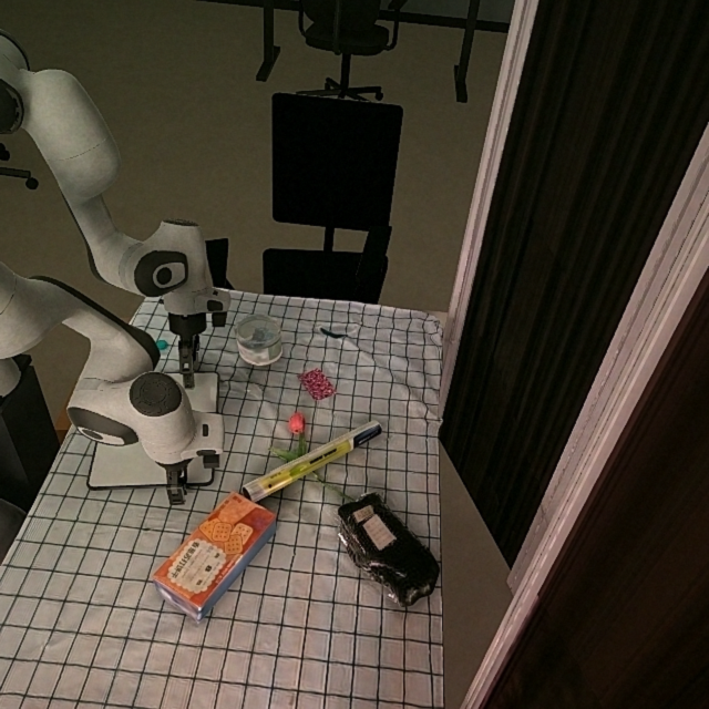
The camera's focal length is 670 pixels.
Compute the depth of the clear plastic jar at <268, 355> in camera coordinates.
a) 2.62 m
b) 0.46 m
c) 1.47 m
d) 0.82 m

c

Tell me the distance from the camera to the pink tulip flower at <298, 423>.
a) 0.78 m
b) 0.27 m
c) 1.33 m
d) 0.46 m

c

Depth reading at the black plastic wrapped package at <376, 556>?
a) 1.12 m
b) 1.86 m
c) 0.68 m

a

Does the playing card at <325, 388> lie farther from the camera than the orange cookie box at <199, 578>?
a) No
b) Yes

b

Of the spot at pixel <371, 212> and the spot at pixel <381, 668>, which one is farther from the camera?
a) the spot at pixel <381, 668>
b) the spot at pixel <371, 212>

b

